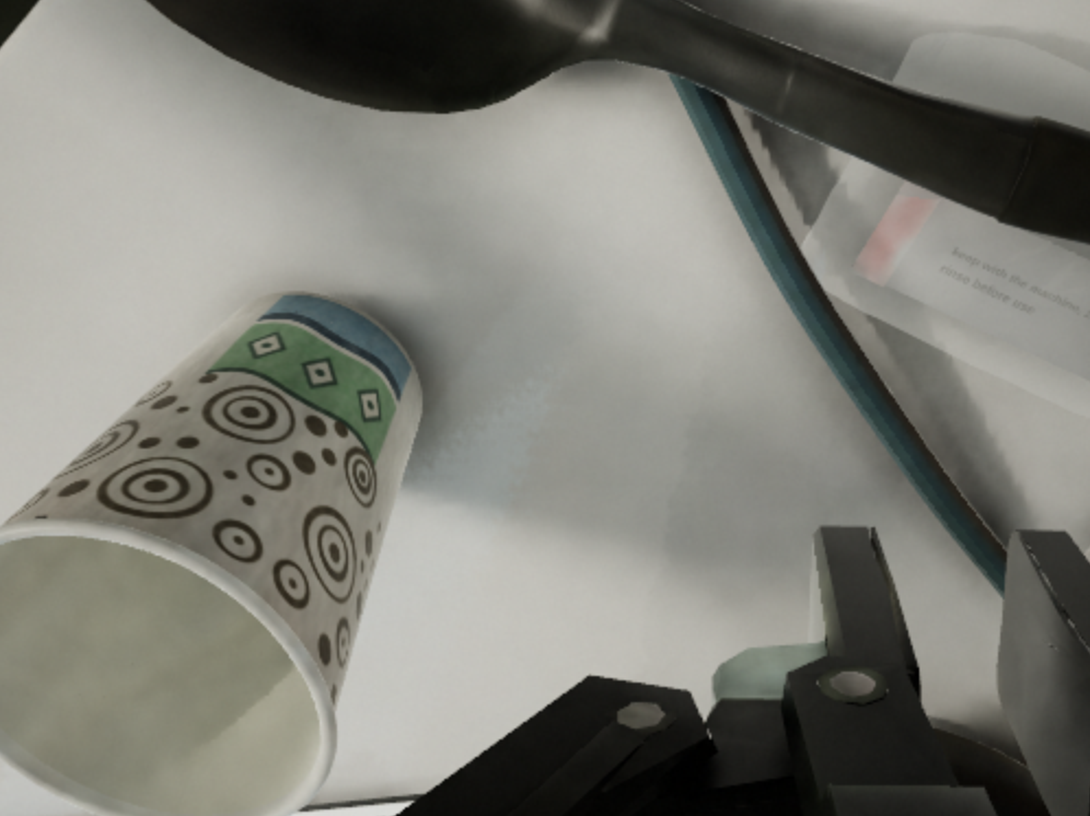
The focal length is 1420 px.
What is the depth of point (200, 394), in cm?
31.6
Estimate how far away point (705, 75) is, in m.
0.291
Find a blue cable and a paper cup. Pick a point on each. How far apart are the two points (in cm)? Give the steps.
Blue cable: pixel (824, 318), depth ≈ 32.5 cm
Paper cup: pixel (154, 609), depth ≈ 35.0 cm
Offset across the image ≈ 17.6 cm
Depth offset = 35.0 - 32.5 = 2.5 cm
Straight-line distance = sqrt(offset across the image^2 + depth offset^2) = sqrt(17.6^2 + 2.5^2) = 17.8 cm
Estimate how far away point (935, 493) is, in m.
0.349
